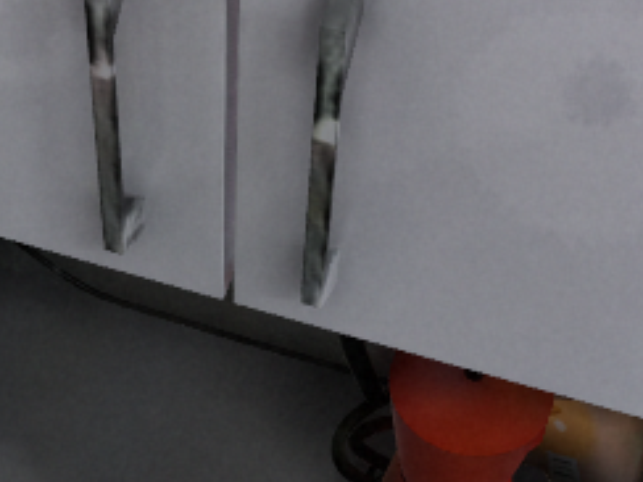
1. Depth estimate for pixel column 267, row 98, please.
approximately 56.8cm
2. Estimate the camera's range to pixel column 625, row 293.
approximately 58.7cm
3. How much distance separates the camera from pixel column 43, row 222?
approximately 66.7cm
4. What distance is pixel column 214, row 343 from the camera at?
approximately 125.4cm
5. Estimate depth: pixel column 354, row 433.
approximately 118.7cm
